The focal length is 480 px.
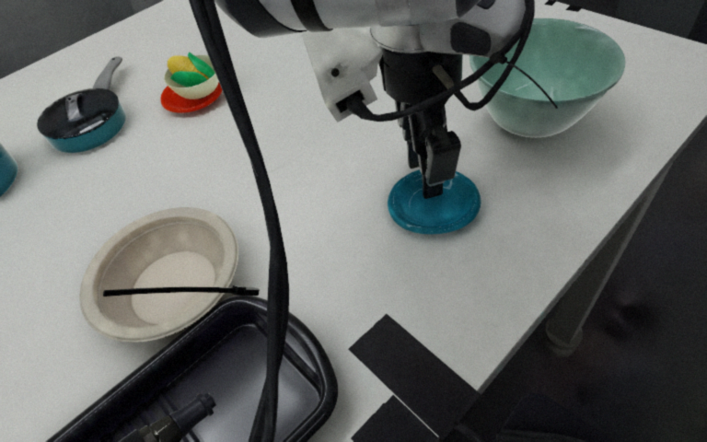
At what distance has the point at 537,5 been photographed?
784 mm

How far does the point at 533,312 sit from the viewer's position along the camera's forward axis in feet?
1.449

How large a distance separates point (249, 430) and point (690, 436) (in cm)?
109.0

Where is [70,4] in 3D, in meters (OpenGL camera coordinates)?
(-0.591, 0.452, -0.996)

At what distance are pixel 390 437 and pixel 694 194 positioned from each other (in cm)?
149.6

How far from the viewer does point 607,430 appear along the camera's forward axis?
3.513 feet

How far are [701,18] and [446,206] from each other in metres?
1.984

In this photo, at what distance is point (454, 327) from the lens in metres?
0.441

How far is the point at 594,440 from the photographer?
14.35 inches

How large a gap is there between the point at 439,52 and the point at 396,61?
0.042m

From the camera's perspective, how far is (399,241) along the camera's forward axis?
51.0cm

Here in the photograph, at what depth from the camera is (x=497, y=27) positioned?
35.4 centimetres

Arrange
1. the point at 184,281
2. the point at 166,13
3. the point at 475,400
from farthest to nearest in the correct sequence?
the point at 166,13 > the point at 184,281 > the point at 475,400

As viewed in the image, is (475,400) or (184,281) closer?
(475,400)

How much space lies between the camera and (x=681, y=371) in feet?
3.719

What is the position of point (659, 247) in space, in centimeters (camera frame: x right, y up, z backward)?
(86.9, -7.4, -135.5)

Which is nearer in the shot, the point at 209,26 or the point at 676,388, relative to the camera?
the point at 209,26
